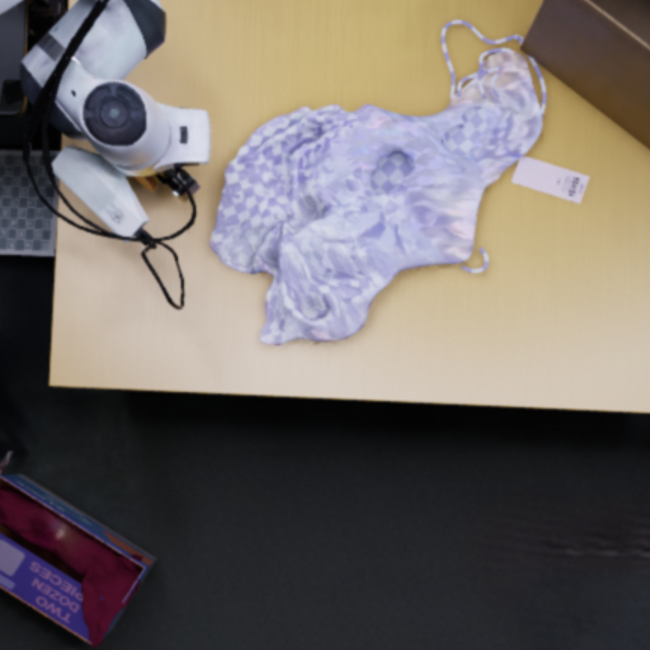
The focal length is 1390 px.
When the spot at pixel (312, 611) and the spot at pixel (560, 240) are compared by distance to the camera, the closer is the spot at pixel (560, 240).
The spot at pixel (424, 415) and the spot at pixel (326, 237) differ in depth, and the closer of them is the spot at pixel (326, 237).
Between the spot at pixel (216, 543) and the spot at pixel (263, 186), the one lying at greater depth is the spot at pixel (216, 543).
